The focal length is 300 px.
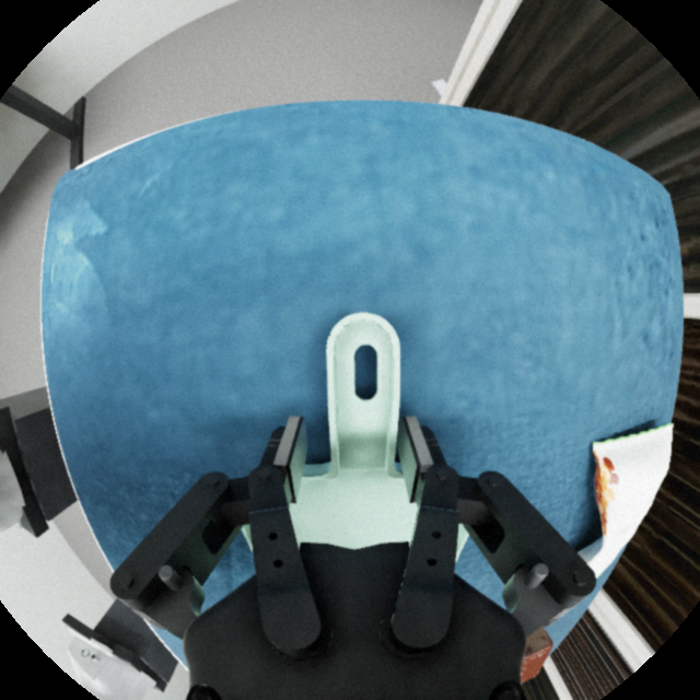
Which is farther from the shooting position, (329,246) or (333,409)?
(329,246)

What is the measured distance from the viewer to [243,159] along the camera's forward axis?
0.147m

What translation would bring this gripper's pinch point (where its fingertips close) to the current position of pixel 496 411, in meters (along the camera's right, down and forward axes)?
(0.088, -0.004, 0.029)

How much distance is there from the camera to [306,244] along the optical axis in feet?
0.506

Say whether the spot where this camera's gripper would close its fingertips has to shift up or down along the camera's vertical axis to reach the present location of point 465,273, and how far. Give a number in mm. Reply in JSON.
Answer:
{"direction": "up", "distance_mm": 85}

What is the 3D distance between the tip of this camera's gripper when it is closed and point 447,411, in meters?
0.063

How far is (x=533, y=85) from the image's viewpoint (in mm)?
256

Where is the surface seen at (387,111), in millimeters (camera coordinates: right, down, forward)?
(24, -151, 143)

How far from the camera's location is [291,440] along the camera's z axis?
0.117 metres

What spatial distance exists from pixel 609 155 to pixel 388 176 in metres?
0.207

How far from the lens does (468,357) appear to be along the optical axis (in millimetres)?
161

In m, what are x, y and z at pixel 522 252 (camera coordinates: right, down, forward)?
(0.105, -0.060, 0.154)

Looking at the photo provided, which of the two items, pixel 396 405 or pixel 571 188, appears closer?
pixel 396 405

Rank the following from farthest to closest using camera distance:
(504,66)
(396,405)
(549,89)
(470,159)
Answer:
(504,66), (549,89), (470,159), (396,405)

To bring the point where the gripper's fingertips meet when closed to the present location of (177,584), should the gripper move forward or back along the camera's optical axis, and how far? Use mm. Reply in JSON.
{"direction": "back", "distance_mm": 83}

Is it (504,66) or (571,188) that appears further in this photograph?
(504,66)

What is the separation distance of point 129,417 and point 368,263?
0.191m

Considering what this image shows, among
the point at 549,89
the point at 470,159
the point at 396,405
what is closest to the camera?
the point at 396,405

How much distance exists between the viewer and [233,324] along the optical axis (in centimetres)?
15.9

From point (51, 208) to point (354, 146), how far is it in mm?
272

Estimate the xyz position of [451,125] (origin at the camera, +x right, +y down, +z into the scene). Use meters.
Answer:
(0.065, -0.144, 0.144)

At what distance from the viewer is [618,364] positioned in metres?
0.161

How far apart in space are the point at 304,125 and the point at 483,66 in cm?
43.4

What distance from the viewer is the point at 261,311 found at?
158 mm

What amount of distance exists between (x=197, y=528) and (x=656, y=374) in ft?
1.102

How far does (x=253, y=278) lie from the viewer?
0.156m

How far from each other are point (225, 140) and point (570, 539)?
42.1 cm
